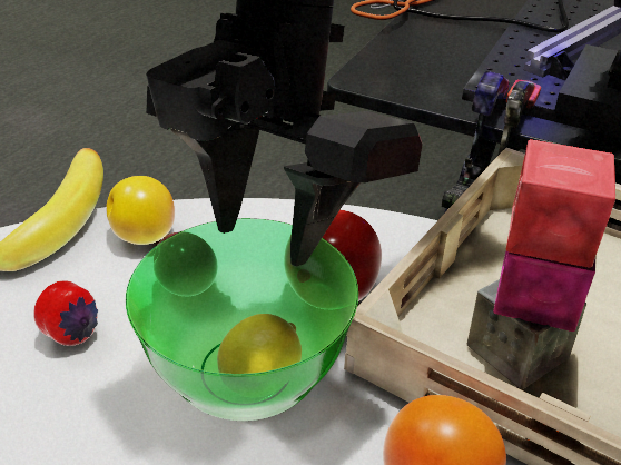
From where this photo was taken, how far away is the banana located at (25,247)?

It's about 24.0 inches away.

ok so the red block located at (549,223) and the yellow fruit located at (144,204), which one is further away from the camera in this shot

The yellow fruit, it's more distant.

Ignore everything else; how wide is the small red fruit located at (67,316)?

1.9 inches wide.

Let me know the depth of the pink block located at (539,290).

19.1 inches.

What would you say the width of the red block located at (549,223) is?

Somewhere near 2.4 inches.

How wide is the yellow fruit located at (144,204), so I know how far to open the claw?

About 2.4 inches, judging by the image.

